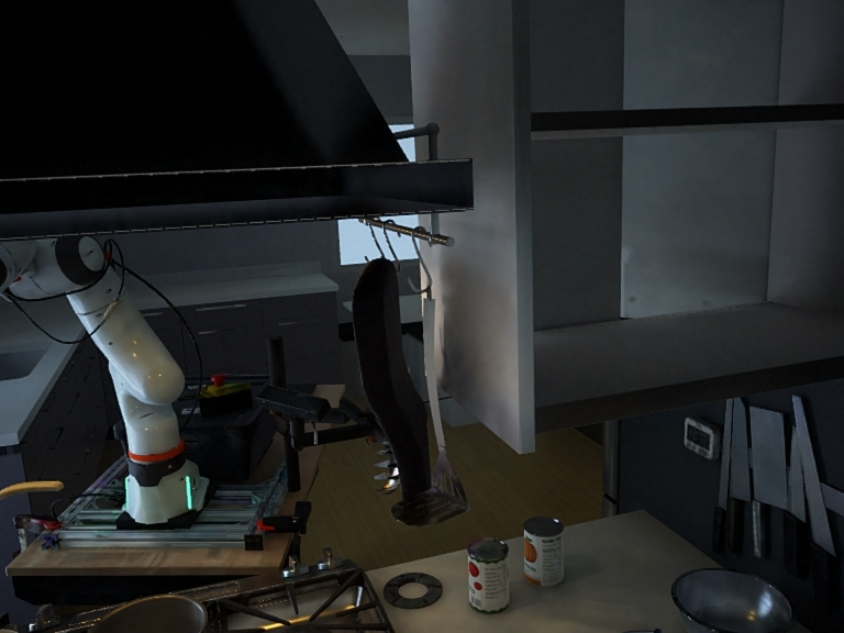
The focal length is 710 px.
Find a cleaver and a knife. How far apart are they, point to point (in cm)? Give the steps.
Cleaver: at (765, 455), depth ~ 124.6 cm
Knife: at (797, 491), depth ~ 118.7 cm
Offset across the image ~ 5.5 cm
Depth offset = 124.6 - 118.7 = 5.9 cm
Straight-line distance = sqrt(offset across the image**2 + depth offset**2) = sqrt(5.5**2 + 5.9**2) = 8.1 cm
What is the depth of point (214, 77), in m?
0.89
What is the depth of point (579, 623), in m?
1.25
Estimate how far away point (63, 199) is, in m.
1.00
